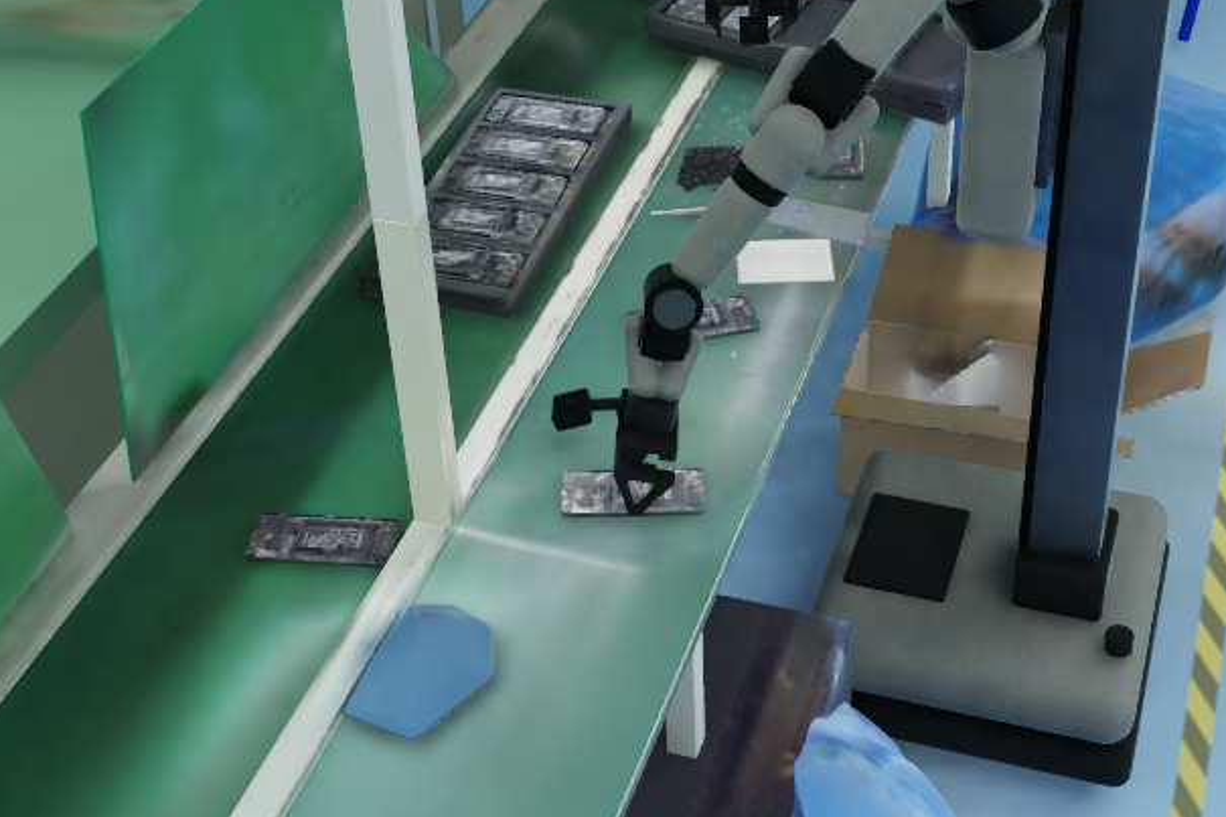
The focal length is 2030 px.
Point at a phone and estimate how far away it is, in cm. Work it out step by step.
Location: (282, 530)
Edges: (251, 536), (394, 543)
Size in the image = √((394 - 251)² + (543 - 536)²) = 143 px
Actual size ≈ 16.5 cm
Depth = focal length · actual size / size in the image = 2030 · 16.5 / 143 = 234.2 cm
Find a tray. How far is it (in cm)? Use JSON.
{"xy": [535, 252], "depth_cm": 271.4}
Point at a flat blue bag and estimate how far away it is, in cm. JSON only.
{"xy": [458, 645], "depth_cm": 211.9}
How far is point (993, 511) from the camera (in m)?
3.072
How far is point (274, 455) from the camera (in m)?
2.430
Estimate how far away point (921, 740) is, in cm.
287.3
